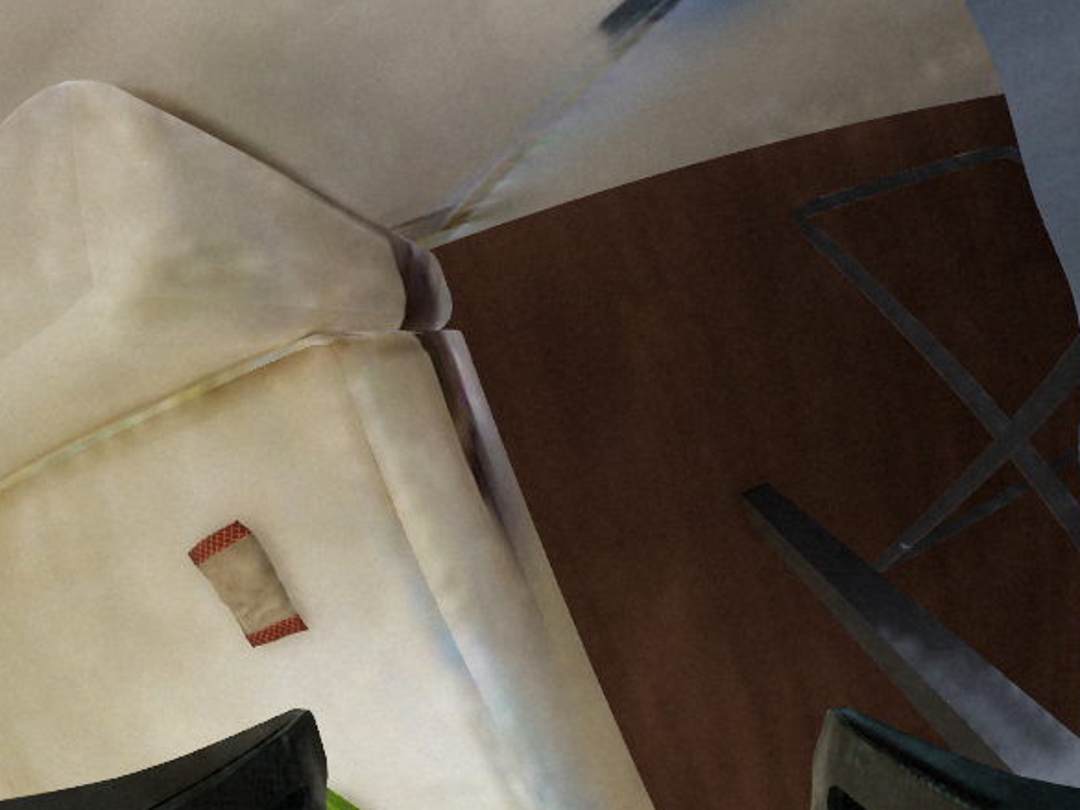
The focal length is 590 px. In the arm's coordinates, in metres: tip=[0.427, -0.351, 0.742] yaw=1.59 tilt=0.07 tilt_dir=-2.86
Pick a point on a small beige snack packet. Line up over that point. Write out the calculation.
Small beige snack packet: at (231, 548)
Spot straight below the gripper: (573, 376)
Offset right in the picture ≈ -0.194 m
Offset up in the picture ≈ -0.063 m
Picture right, in the arm's axes = (cos(yaw), sin(yaw)) = (cos(1.59), sin(1.59)) = (-0.019, 1.000)
Picture up, in the arm's axes = (-sin(yaw), cos(yaw)) = (-1.000, -0.019)
Move = offset right × picture right + offset up × picture up = -0.194 × (-0.019, 1.000) + (-0.063) × (-1.000, -0.019) = (0.067, -0.193) m
Goal = tip + move = (0.427, -0.351) + (0.067, -0.193) = (0.494, -0.544) m
Distance to move = √(0.067² + (-0.193)²) = 0.204 m
Lined up before the move (within 0.02 m)? 0.204 ≥ 0.02, so no
